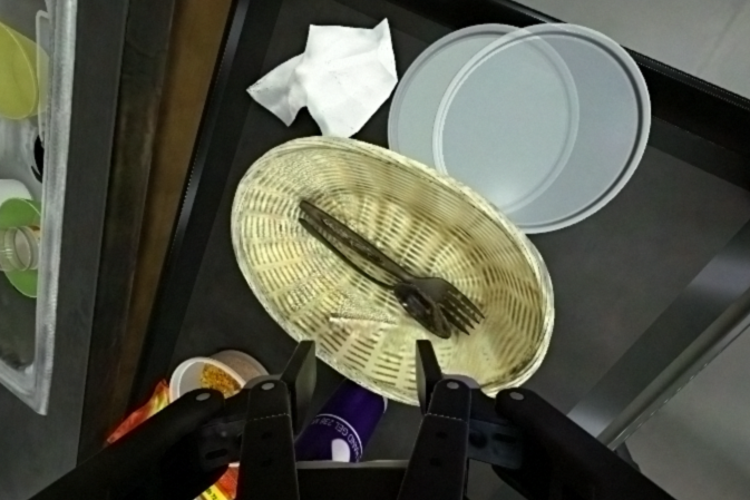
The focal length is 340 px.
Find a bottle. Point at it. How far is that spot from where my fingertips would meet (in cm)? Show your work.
Where the fingertips would meet: pixel (366, 358), depth ≈ 16.0 cm
Bottle: pixel (11, 246), depth ≈ 44.3 cm
Ahead = object depth - fingertip depth = 44.3 - 16.0 = 28.3 cm
Right of the fingertips ≈ -46.9 cm
Down from the fingertips ≈ -5.6 cm
Distance = √(ahead² + right² + down²) = √(28.3² + (-46.9)² + (-5.6)²) = 55.1 cm
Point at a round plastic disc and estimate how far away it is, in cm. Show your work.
Pixel: (574, 114)
Opposite edges: (465, 63), (628, 179)
Span in the image = √((628 - 465)² + (179 - 63)²) = 200 px
Physical span ≈ 11.7 cm
Distance = focal length · physical span / span in the image = 340 · 11.7 / 200 = 19.9 cm
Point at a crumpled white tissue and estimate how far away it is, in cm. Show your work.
Pixel: (332, 94)
Opposite edges: (287, 125), (387, 23)
Span in the image = √((387 - 287)² + (125 - 23)²) = 143 px
Physical span ≈ 10.6 cm
Distance = focal length · physical span / span in the image = 340 · 10.6 / 143 = 25.2 cm
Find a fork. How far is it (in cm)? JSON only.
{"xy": [434, 291], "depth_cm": 26.6}
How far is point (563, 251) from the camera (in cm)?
23.8
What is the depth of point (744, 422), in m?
0.912
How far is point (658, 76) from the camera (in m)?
0.186
